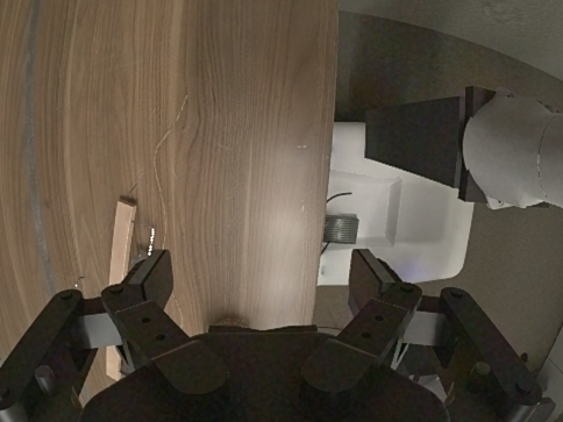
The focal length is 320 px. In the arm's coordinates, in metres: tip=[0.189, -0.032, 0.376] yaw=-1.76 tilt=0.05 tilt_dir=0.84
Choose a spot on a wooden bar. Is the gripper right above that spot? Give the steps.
Wooden bar: at (123, 230)
Where the gripper would land: (267, 178)
Error right in the picture ≈ -0.206 m
Error up in the picture ≈ -0.069 m
Picture right, in the arm's axes = (cos(yaw), sin(yaw)) = (cos(-1.76), sin(-1.76)) = (-0.188, -0.982)
Picture up, in the arm's axes = (-sin(yaw), cos(yaw)) = (0.982, -0.188)
Move = error right × picture right + error up × picture up = -0.206 × (-0.188, -0.982) + (-0.069) × (0.982, -0.188) = (-0.029, 0.215) m
New position = tip + move = (0.189, -0.032) + (-0.029, 0.215) = (0.160, 0.183) m
Length of the move = √((-0.029)² + 0.215²) = 0.217 m
Lined up (within 0.02 m)? 0.217 ≥ 0.02, so no
